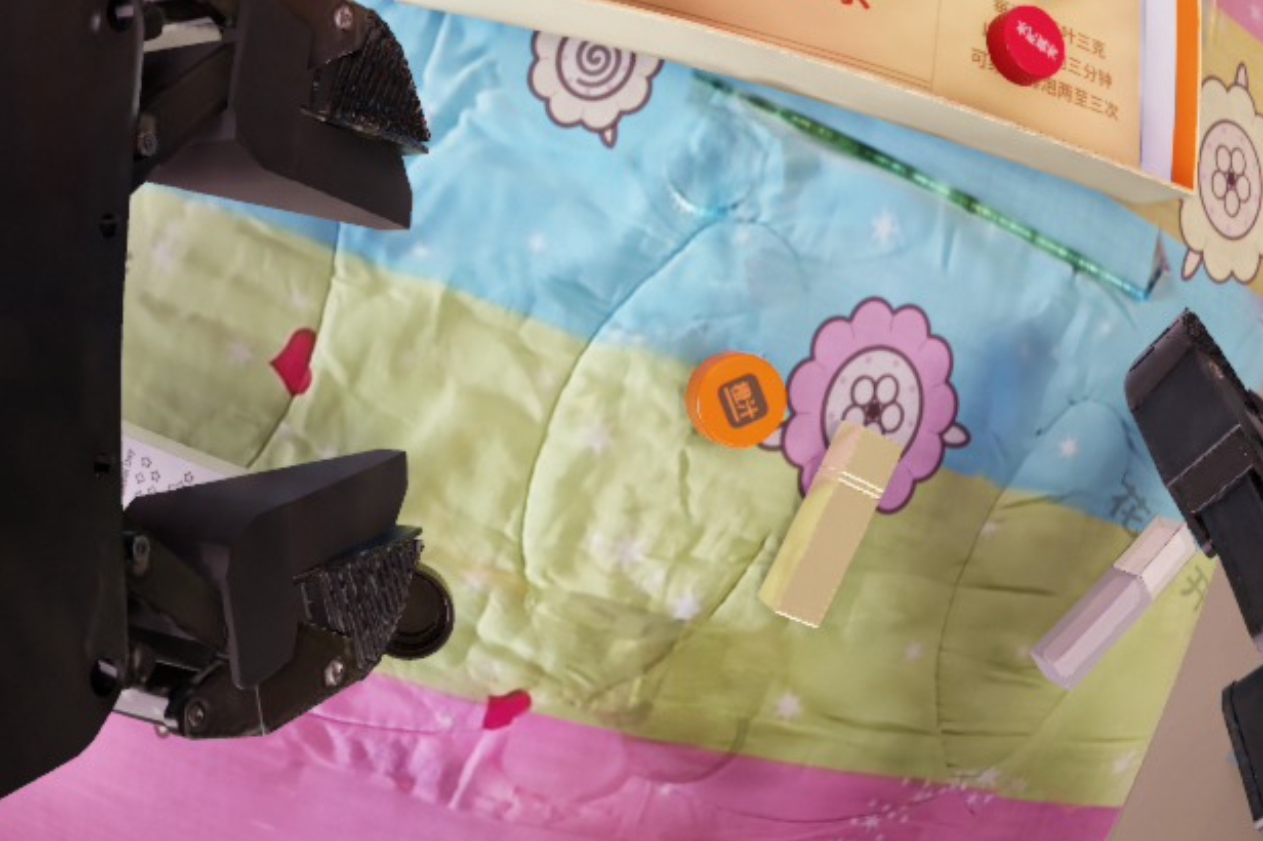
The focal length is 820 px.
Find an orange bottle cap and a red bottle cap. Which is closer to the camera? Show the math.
Orange bottle cap: at (730, 382), depth ≈ 25.6 cm
Red bottle cap: at (1036, 48), depth ≈ 28.5 cm
Compare the depths: 25.6 < 28.5
Answer: orange bottle cap
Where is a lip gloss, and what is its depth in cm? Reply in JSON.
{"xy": [1091, 612], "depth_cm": 30.2}
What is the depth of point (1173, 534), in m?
0.31
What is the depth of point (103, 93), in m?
0.06
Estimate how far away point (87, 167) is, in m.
0.06
